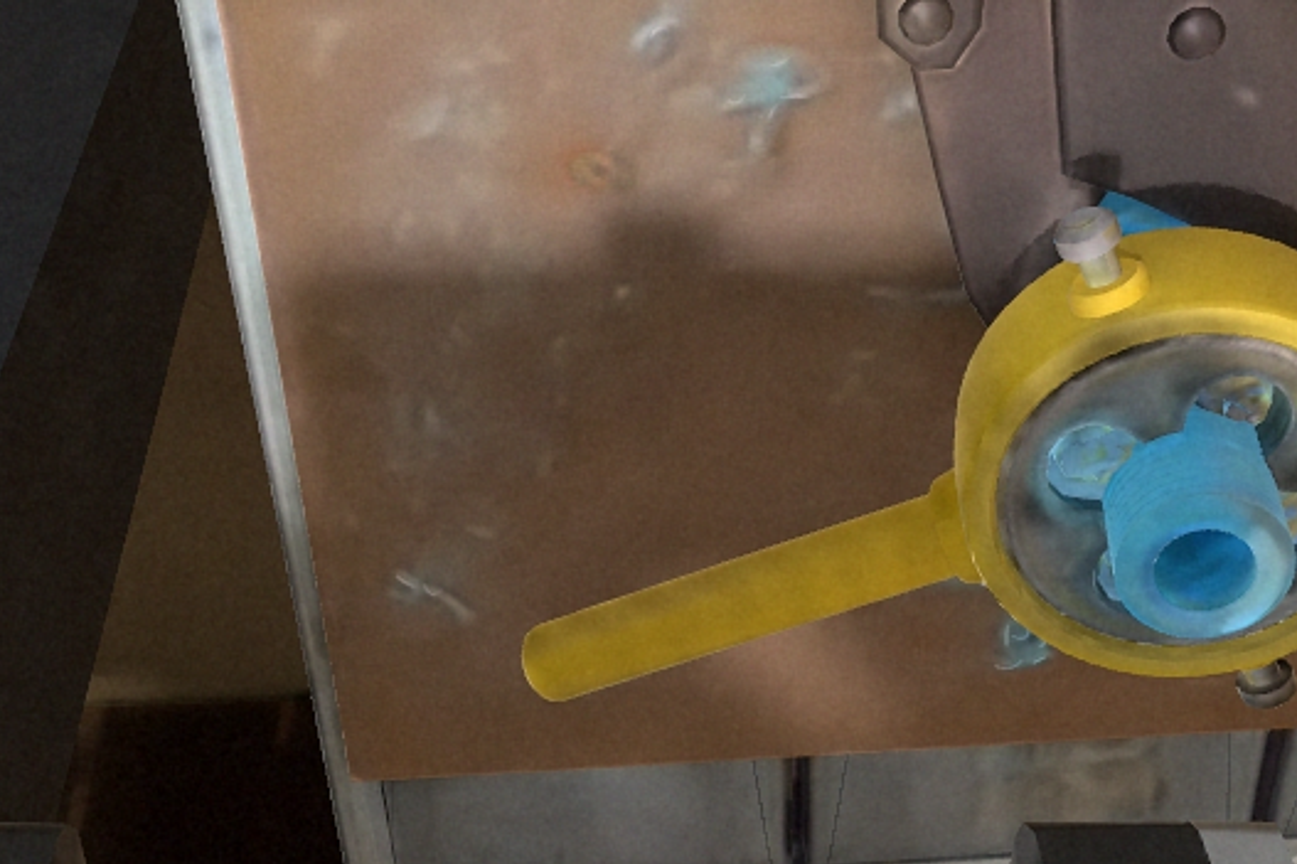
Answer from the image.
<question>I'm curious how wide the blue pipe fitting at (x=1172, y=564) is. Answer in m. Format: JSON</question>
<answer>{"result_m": 0.021}</answer>
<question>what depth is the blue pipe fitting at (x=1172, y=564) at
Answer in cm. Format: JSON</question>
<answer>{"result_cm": 25.3}</answer>
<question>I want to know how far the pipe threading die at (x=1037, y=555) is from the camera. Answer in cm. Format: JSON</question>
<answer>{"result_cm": 26.2}</answer>
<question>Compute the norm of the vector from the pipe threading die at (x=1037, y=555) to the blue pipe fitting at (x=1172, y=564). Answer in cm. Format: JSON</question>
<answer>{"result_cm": 1.8}</answer>
